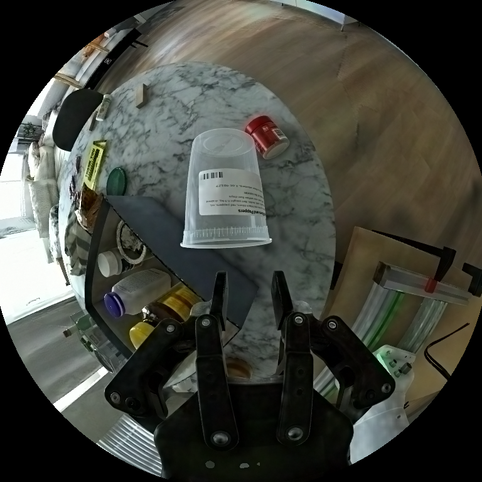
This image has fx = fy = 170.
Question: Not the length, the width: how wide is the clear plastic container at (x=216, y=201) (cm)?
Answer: That'd be about 8.7 cm.

